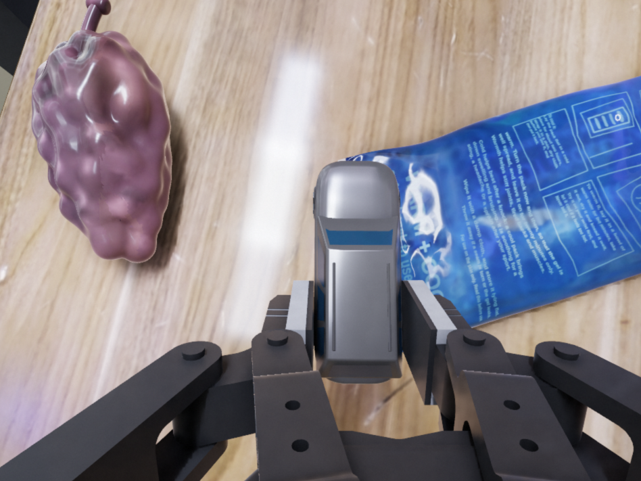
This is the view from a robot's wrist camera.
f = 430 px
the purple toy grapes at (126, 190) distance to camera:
0.220m
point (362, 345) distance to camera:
0.127m
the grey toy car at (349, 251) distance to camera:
0.131m
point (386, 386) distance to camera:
0.247m
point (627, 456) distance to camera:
0.241m
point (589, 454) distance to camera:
0.092m
